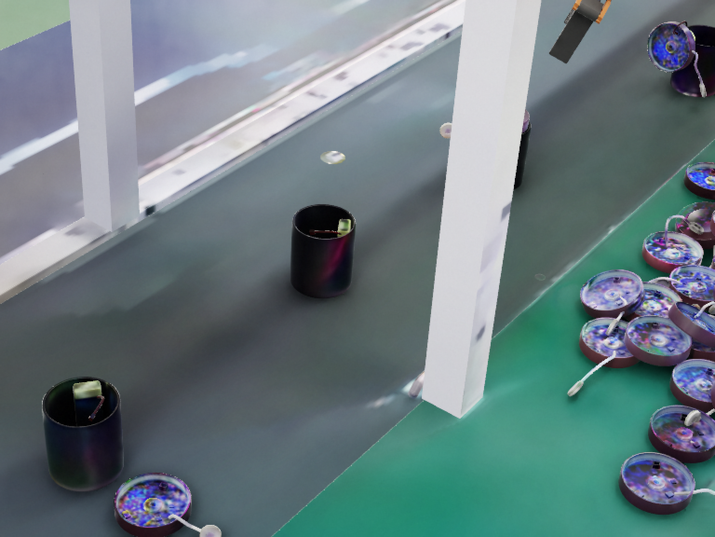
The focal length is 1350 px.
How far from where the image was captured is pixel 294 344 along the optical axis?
125.8 centimetres

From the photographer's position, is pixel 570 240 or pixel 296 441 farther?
pixel 570 240

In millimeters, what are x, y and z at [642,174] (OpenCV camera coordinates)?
(327, -107, 1541)

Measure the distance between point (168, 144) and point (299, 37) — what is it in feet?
1.038

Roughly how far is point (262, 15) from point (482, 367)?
796mm

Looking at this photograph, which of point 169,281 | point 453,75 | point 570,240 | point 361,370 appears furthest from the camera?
point 453,75

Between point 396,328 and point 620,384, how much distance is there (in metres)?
0.217

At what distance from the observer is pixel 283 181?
1.485m

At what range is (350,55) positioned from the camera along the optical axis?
1722 millimetres

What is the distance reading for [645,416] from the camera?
119.2 centimetres

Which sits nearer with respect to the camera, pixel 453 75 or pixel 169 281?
pixel 169 281

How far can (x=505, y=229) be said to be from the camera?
108.5cm

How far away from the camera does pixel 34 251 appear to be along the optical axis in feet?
4.388

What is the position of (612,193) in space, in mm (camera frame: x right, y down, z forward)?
(285, -84, 1504)

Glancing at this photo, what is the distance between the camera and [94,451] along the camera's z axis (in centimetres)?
106.6

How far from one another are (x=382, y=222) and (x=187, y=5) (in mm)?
551

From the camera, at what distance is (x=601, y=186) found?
4.968ft
